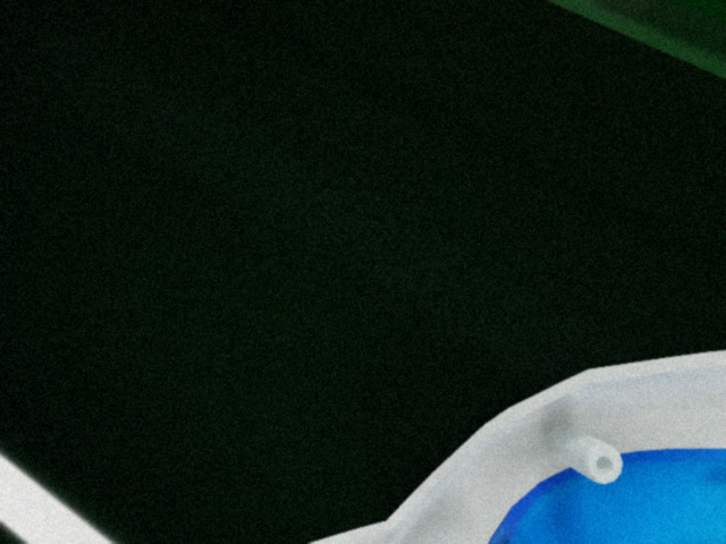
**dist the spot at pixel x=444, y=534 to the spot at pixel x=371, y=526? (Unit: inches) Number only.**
0.6

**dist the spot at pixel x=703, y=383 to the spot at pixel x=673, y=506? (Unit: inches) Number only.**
0.8

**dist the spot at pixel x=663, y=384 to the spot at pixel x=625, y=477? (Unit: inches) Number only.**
0.7

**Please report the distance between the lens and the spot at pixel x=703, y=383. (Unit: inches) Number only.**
3.2

